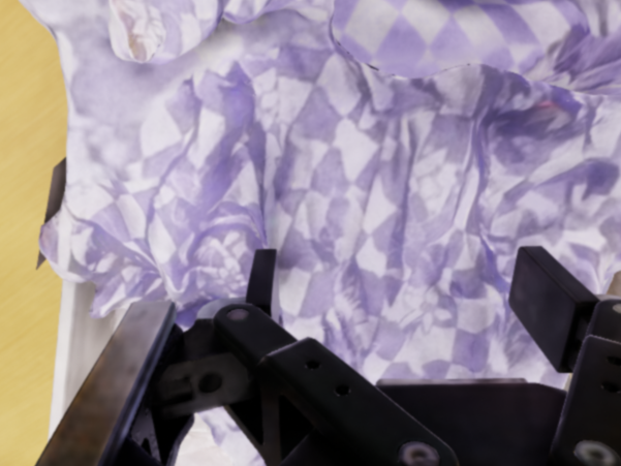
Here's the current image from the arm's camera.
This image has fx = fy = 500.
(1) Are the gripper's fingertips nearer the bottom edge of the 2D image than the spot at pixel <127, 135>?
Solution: Yes.
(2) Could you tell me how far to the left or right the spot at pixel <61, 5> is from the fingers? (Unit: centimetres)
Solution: Left by 10.3 cm.
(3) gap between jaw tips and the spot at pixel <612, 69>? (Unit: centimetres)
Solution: 9.4 cm.
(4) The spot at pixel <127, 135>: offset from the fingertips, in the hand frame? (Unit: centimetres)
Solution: Left by 8.7 cm / up by 4.0 cm / forward by 1.3 cm.
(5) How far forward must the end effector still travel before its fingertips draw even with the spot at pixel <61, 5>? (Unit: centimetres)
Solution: 1.7 cm.
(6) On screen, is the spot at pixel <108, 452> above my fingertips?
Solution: No.
